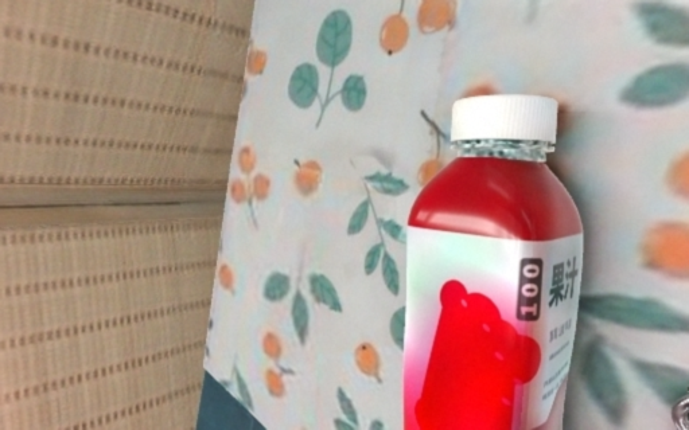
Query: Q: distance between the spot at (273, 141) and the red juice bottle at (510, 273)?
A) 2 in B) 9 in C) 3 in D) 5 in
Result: B) 9 in
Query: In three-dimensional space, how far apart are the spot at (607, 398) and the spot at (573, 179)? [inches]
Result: 4 in
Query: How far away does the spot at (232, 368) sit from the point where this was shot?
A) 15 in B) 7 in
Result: A) 15 in
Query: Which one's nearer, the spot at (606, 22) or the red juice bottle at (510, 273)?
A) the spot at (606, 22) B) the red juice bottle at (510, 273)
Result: B) the red juice bottle at (510, 273)
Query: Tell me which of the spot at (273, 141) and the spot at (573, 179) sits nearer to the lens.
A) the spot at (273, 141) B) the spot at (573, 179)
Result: B) the spot at (573, 179)
